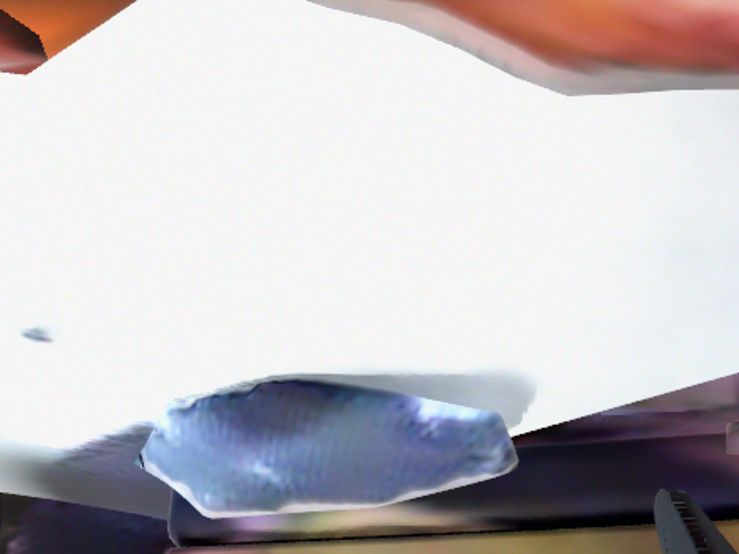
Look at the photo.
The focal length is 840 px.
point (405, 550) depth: 371 millimetres
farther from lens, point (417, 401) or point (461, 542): point (461, 542)
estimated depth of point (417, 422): 307 millimetres
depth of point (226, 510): 360 millimetres
